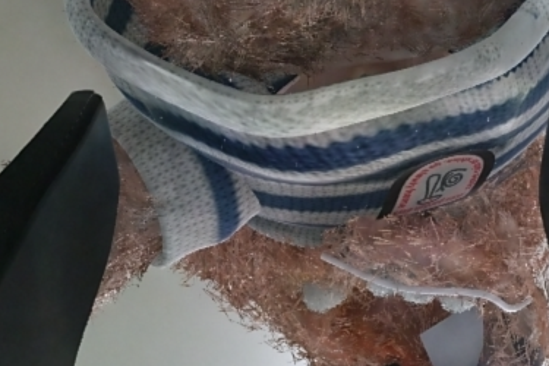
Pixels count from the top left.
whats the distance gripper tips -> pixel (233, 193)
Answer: The fingertips are 92 mm from pixel (233, 193).
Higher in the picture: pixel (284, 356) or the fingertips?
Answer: The fingertips are higher in the picture.
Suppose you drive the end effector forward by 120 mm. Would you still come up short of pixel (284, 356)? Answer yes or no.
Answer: Yes.
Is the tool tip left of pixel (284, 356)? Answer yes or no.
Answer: No.
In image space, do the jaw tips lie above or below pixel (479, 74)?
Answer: The jaw tips appear below pixel (479, 74) in the image.
